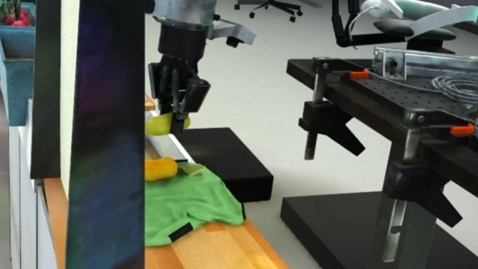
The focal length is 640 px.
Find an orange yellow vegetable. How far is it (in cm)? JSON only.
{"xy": [157, 174], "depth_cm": 102.8}
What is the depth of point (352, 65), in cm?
109.8
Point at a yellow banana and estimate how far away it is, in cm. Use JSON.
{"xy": [156, 122], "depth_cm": 102.3}
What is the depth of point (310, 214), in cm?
207.3
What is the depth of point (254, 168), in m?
2.319
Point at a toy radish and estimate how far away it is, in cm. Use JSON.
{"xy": [19, 22], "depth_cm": 131.1}
